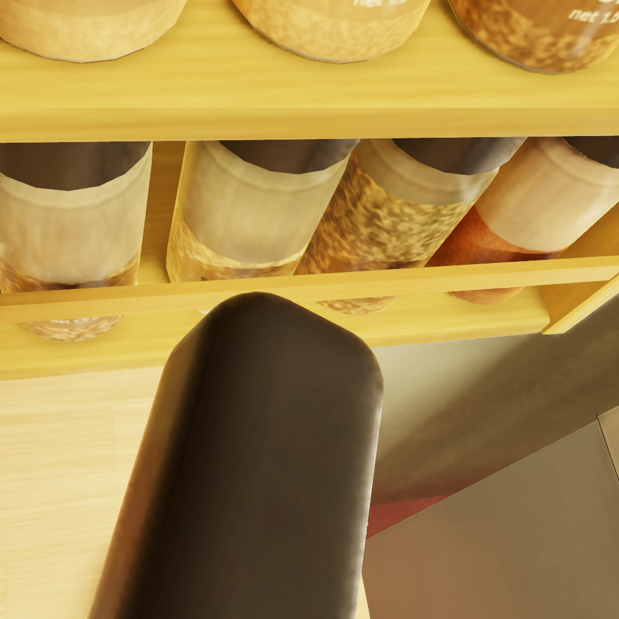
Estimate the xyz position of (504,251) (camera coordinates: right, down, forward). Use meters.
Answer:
(0.061, -0.018, 0.255)

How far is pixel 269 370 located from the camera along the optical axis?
10.9 centimetres

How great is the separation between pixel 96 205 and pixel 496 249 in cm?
12.9

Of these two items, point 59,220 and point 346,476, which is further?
point 59,220

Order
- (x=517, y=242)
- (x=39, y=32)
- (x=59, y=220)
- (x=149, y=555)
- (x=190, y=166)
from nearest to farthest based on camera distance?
(x=149, y=555), (x=39, y=32), (x=59, y=220), (x=190, y=166), (x=517, y=242)

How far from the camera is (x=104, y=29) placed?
0.436ft

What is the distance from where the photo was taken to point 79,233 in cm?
18.8

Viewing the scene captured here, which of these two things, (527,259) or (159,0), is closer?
(159,0)

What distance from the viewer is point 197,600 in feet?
0.30

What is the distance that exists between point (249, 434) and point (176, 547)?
0.054 ft

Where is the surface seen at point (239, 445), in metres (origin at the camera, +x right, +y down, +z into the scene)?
(-0.009, 0.017, 0.102)

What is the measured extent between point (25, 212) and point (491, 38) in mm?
105

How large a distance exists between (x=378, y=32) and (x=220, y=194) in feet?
0.22

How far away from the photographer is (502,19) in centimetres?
15.6

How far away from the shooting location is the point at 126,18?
133mm

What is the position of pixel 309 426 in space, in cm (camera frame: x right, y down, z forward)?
(0.0, 1.6, 10.9)

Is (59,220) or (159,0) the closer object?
(159,0)

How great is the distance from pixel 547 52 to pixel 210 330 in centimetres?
9.1

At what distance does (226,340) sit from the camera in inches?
4.41

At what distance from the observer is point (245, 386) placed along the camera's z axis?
10.7 cm

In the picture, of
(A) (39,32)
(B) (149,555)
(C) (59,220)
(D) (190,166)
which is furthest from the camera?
(D) (190,166)

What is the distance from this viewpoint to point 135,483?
0.370 ft
